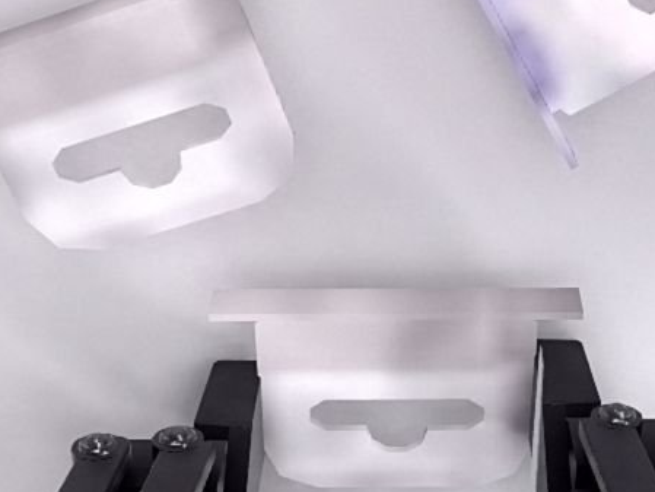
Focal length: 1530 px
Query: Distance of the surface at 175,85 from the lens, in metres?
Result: Somewhere near 0.206 m.
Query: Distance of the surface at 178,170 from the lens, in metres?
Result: Maybe 0.215 m.
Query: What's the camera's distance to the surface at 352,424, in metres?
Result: Depth: 0.233 m.
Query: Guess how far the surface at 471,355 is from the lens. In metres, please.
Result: Somewhere near 0.219 m.
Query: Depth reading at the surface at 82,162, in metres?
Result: Depth: 0.215 m.
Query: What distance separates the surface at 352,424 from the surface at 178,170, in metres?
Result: About 0.048 m, straight-line.
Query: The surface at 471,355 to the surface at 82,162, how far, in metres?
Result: I'd say 0.061 m.
